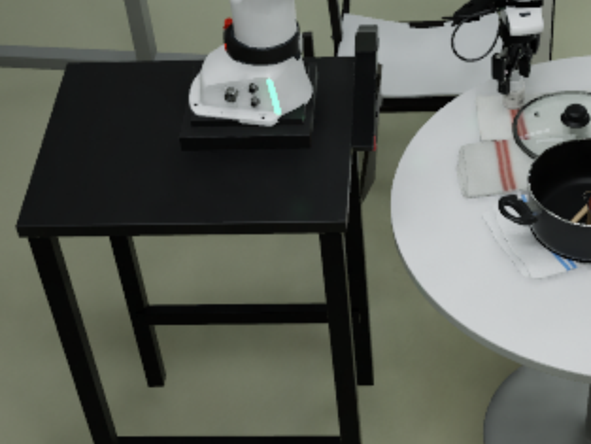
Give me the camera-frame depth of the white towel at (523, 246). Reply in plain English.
It's roughly 2.44 m from the lens.
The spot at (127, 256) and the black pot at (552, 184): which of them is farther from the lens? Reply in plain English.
Looks like the spot at (127, 256).
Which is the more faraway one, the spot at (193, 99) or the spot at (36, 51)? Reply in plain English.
That's the spot at (36, 51).
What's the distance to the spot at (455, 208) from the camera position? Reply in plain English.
Approximately 2.54 m.
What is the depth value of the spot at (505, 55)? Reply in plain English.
2.62 m.
